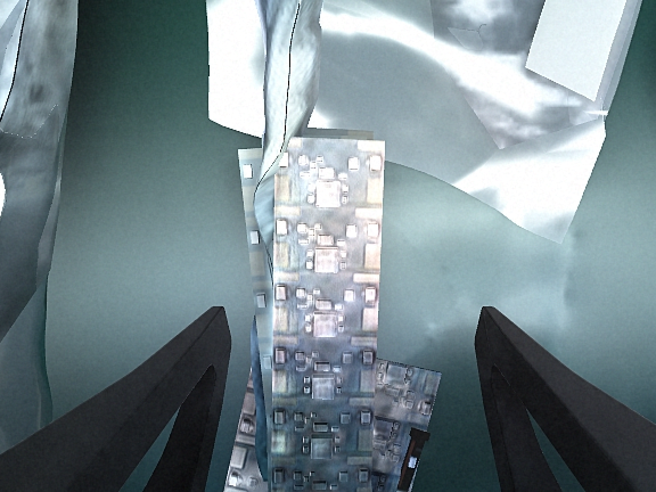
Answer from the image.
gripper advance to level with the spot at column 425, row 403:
2.0 centimetres
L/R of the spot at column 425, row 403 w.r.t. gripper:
right
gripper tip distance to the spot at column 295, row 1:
9.9 centimetres
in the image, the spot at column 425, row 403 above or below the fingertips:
below
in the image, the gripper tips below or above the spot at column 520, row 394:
above
